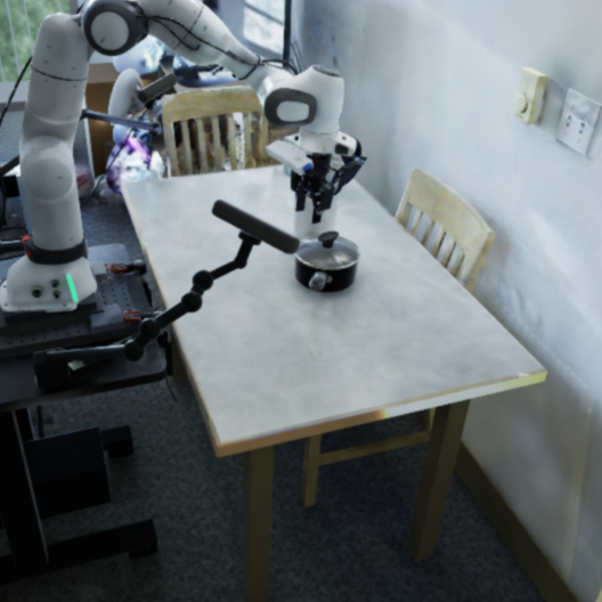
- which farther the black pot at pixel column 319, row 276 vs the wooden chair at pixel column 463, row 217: The wooden chair.
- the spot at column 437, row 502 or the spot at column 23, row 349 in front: The spot at column 23, row 349.
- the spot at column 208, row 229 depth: 7 ft.
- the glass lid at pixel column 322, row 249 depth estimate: 6 ft.
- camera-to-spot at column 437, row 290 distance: 6 ft.
